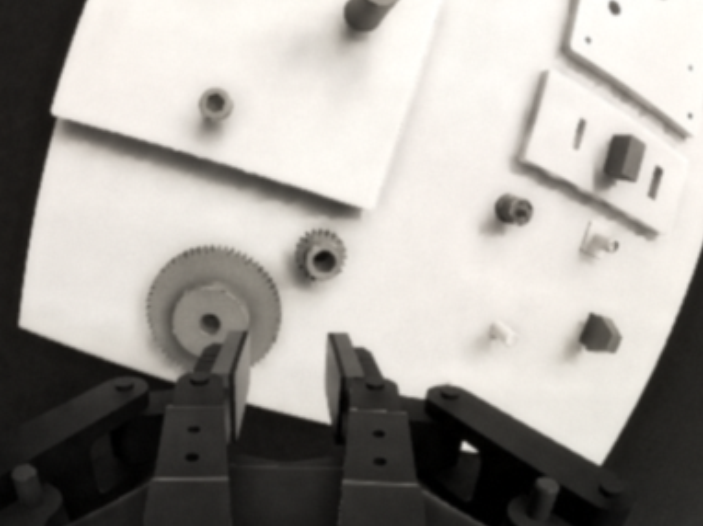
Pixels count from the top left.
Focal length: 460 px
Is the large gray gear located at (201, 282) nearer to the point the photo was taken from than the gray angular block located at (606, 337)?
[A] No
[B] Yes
B
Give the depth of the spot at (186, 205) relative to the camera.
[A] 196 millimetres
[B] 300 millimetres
A
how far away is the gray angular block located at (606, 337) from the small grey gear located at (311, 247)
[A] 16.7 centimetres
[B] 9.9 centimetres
A
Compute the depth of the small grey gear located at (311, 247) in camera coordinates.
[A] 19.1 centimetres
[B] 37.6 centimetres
A
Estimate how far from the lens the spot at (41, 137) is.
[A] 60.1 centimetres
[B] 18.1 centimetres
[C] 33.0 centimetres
B
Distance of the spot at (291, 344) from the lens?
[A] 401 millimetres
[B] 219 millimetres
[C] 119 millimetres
B
